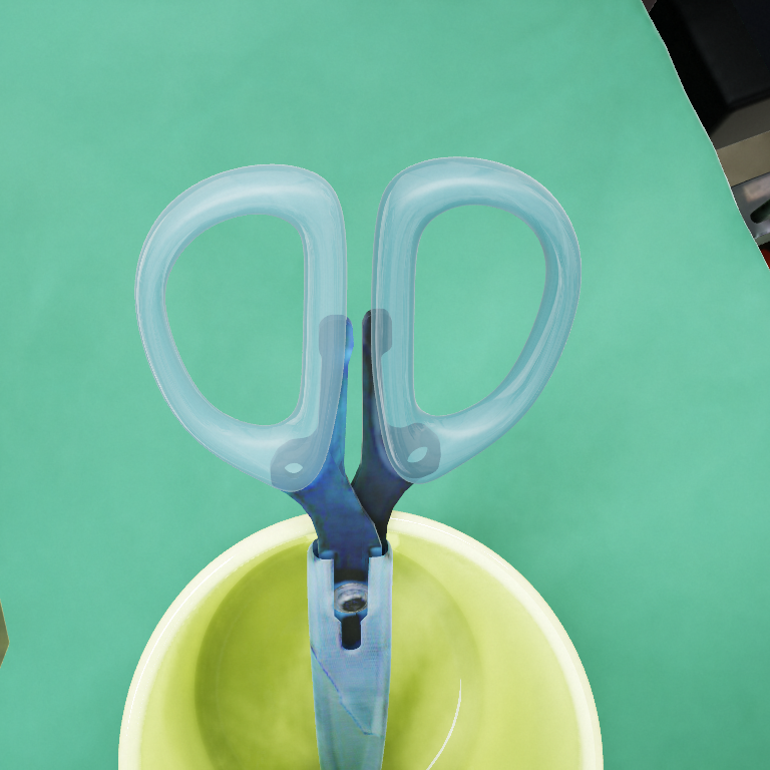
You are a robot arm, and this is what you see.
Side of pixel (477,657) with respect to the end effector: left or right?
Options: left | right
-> right
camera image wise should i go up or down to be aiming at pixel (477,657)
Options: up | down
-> down
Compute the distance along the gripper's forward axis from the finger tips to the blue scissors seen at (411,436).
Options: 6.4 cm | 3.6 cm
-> 3.6 cm
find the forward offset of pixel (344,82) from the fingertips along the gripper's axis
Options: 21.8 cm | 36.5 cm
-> 21.8 cm
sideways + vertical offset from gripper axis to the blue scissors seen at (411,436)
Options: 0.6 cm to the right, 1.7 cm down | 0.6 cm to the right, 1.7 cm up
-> 0.6 cm to the right, 1.7 cm down
